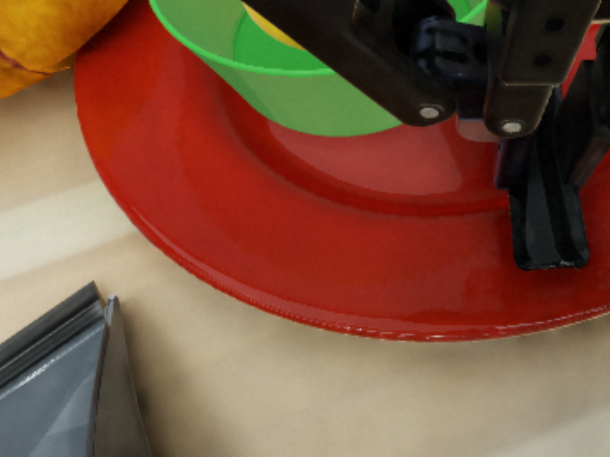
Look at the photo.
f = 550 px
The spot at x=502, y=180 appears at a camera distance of 14.4 centimeters.
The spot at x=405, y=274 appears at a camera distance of 14.8 centimeters.
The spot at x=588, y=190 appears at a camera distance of 14.9 centimeters.
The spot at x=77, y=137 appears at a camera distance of 22.6 centimeters.
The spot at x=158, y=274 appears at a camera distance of 19.2 centimeters.
